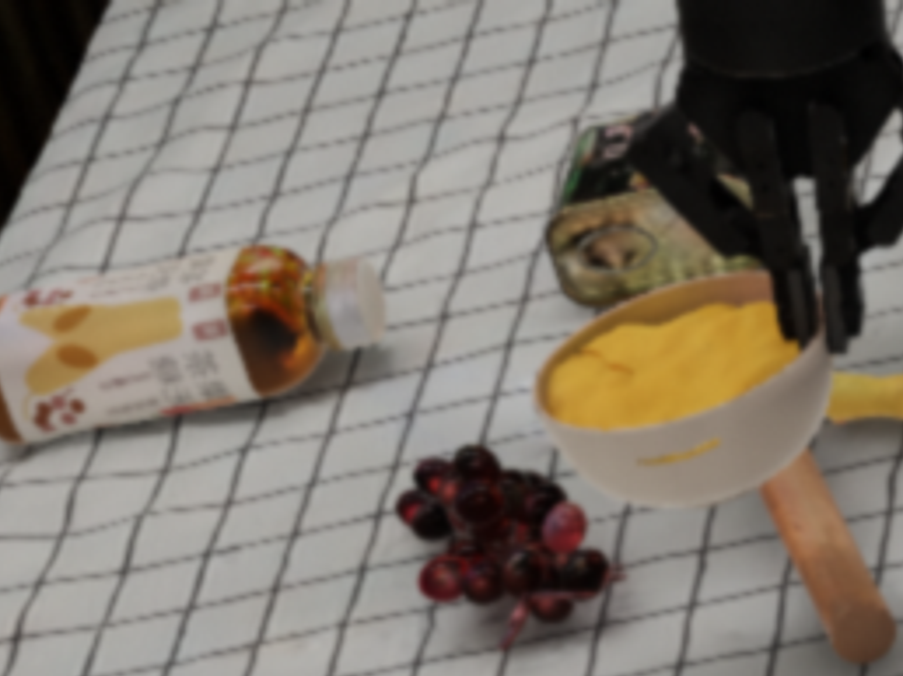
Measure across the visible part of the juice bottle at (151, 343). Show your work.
True size ≈ 6.8 cm
Opposite edges: (136, 266), (166, 416)
Apparent size = sqrt((166 - 136)^2 + (416 - 266)^2) = 153 px
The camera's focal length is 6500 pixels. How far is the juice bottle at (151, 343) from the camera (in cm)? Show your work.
Depth = focal length * true size / apparent size = 6500 * 6.8 / 153 = 288.9 cm
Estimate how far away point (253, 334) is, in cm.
281.5
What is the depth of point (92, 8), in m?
3.41
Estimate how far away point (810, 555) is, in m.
2.49
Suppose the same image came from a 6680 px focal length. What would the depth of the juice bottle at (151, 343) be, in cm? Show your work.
Depth = focal length * true size / apparent size = 6680 * 6.8 / 153 = 296.9 cm
